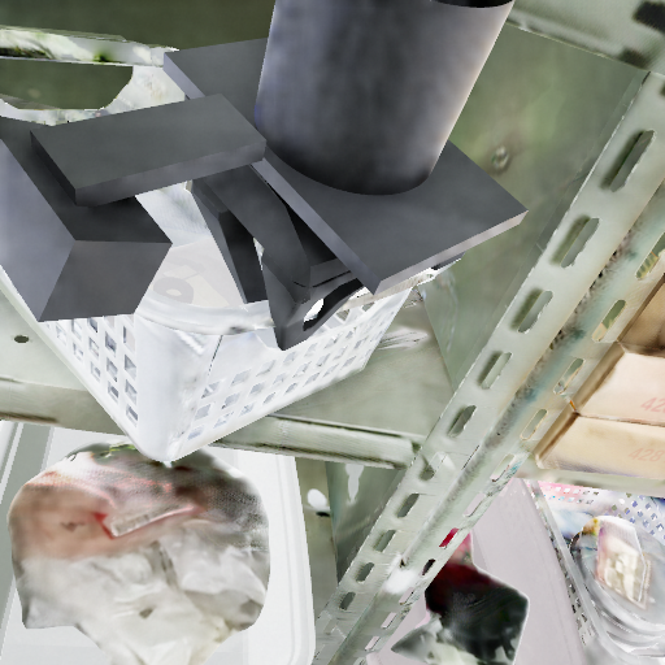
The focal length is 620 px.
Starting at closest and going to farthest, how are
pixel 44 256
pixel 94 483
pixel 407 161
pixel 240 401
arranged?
pixel 44 256 < pixel 407 161 < pixel 240 401 < pixel 94 483

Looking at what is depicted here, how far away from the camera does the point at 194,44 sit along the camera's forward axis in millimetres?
555

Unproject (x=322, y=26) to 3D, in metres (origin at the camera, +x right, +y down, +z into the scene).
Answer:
(-0.002, -0.070, 0.141)

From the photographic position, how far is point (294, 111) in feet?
0.523

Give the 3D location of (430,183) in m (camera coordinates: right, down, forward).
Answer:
(0.029, -0.044, 0.184)

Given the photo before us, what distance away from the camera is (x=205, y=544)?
1.577 ft

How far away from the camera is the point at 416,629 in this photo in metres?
0.586

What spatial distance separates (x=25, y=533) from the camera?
0.453 metres

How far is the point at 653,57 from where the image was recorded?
0.776 feet

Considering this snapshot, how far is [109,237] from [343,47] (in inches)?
2.68

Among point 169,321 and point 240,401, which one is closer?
point 169,321

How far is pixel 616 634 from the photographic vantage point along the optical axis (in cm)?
68.5

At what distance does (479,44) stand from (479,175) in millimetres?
52

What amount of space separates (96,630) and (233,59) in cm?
40.2

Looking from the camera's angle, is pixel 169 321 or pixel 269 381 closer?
pixel 169 321

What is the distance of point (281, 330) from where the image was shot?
0.232 m

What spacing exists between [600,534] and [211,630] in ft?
1.550
